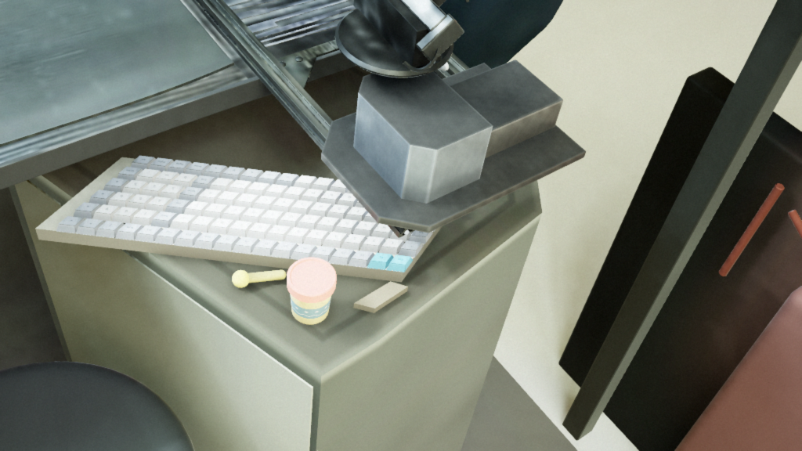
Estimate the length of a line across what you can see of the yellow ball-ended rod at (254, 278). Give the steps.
Real size ≈ 5.0 cm
Edges: (231, 278), (283, 278)
Size in the image = 283 − 231 = 52 px
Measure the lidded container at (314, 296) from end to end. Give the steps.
Real size ≈ 6.4 cm
Edges: (311, 257), (311, 323)
Size in the image = 323 − 257 = 66 px
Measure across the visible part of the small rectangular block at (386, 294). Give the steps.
Real size ≈ 4.9 cm
Edges: (361, 309), (402, 285)
Size in the image = √((402 − 361)² + (309 − 285)²) = 48 px
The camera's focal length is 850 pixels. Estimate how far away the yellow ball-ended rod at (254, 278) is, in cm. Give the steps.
Distance = focal length × real size / size in the image = 850 × 5.0 / 52 = 81.7 cm
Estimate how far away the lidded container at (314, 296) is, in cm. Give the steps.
Distance = focal length × real size / size in the image = 850 × 6.4 / 66 = 82.4 cm
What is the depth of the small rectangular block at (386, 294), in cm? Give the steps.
Distance = focal length × real size / size in the image = 850 × 4.9 / 48 = 86.8 cm
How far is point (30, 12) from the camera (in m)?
0.900
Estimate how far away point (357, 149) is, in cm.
77.3
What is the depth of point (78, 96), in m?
0.822
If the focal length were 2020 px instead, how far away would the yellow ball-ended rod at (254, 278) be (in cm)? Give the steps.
Distance = focal length × real size / size in the image = 2020 × 5.0 / 52 = 194.2 cm
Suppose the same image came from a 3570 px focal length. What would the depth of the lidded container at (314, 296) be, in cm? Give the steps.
Distance = focal length × real size / size in the image = 3570 × 6.4 / 66 = 346.2 cm
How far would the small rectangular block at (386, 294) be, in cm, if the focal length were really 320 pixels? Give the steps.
Distance = focal length × real size / size in the image = 320 × 4.9 / 48 = 32.7 cm
